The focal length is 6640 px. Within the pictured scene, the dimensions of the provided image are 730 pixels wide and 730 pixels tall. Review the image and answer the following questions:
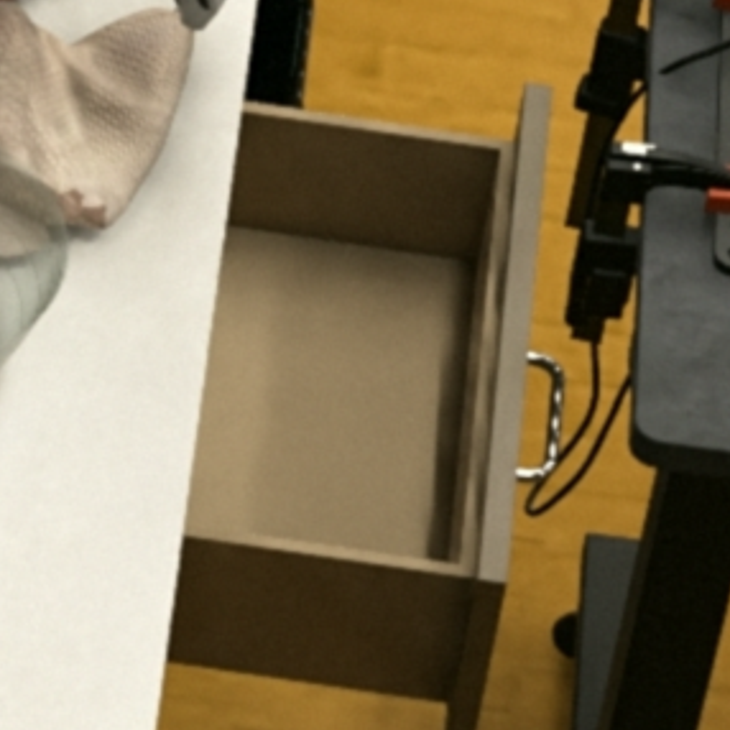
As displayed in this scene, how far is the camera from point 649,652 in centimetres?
453.9

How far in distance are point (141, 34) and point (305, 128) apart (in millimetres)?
166

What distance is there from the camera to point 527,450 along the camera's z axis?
5.150m

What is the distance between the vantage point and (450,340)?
4.245m

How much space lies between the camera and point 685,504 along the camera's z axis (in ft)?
14.541

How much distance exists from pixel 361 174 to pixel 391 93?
1.166 meters

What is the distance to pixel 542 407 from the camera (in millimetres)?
5185

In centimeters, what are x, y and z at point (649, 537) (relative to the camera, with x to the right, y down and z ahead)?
(19.2, 11.7, 449.8)

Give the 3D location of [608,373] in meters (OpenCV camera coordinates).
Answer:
(0.191, 0.007, 5.219)

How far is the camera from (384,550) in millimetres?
4112

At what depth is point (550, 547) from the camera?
5.083 metres

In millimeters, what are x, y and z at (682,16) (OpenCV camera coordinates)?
(204, -224, 4276)

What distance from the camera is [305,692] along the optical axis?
194.85 inches

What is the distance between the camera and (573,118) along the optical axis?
17.767ft
